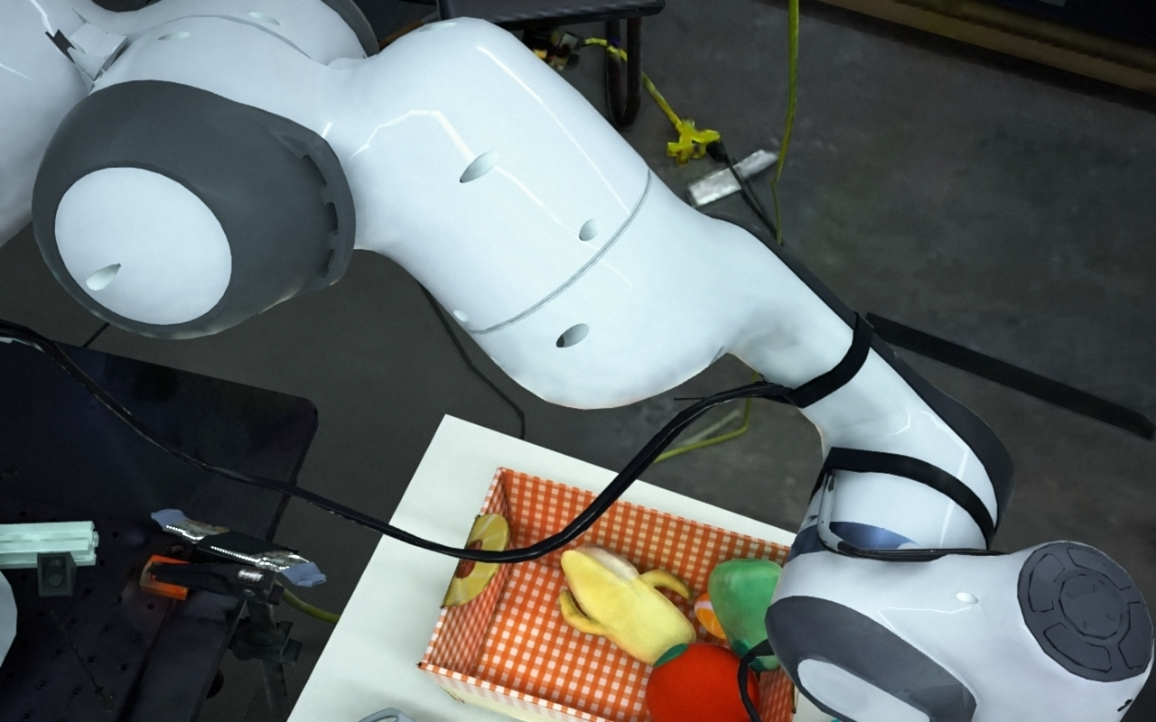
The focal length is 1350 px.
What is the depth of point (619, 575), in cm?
104.9
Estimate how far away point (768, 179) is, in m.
2.48
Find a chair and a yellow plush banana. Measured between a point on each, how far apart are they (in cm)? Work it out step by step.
Chair: pixel (613, 57), depth ≈ 261.3 cm
Yellow plush banana: pixel (638, 631), depth ≈ 103.2 cm
Gap across the image ≈ 79.3 cm
Depth gap = 261.3 - 103.2 = 158.1 cm
Distance = sqrt(gap across the image^2 + depth gap^2) = sqrt(79.3^2 + 158.1^2) = 176.9 cm
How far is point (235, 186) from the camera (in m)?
0.50
